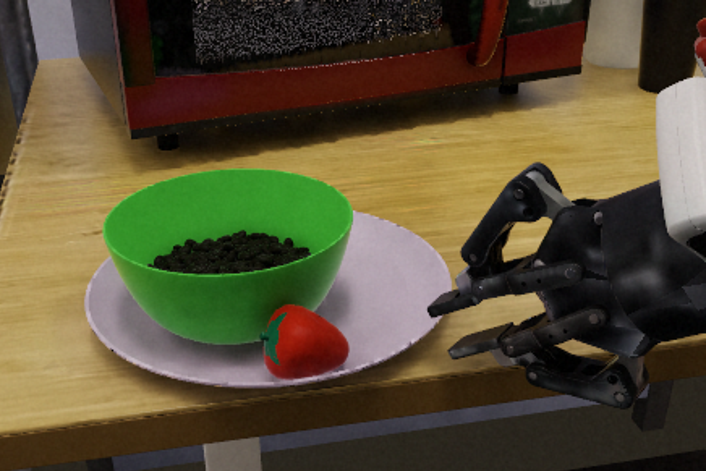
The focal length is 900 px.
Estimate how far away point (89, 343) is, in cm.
58.6
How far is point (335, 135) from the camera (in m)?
0.90
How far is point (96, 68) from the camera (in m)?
0.95
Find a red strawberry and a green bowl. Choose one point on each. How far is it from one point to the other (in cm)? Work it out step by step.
Red strawberry: pixel (301, 348), depth ≈ 50.1 cm
Green bowl: pixel (287, 195), depth ≈ 63.2 cm
Offset across the image ≈ 10.3 cm
Depth offset = 63.2 - 50.1 = 13.1 cm
Distance = √(offset across the image² + depth offset²) = √(10.3² + 13.1²) = 16.7 cm
